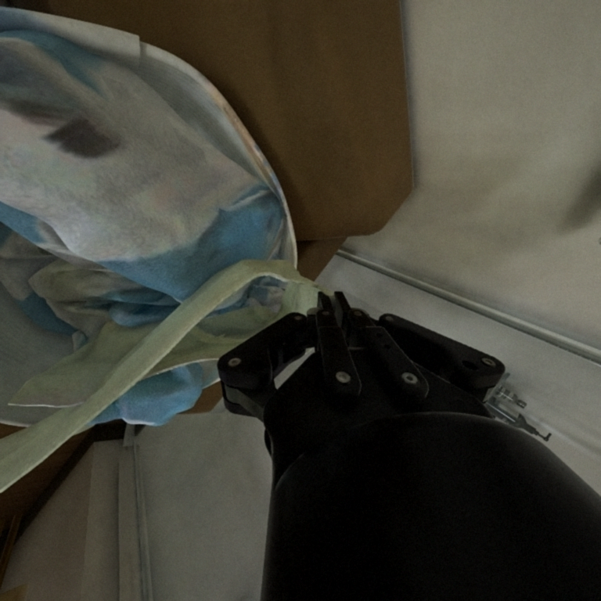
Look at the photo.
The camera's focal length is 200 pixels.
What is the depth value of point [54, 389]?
164 millimetres.
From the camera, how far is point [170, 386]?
Close to 297 millimetres.
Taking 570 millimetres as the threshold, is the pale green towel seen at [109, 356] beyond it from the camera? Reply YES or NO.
NO
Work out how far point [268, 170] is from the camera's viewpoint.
That's 276 millimetres.
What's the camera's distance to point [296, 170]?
I'd say 308 millimetres.
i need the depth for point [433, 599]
I'd estimate 22 millimetres.
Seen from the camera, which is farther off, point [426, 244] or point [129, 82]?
point [426, 244]
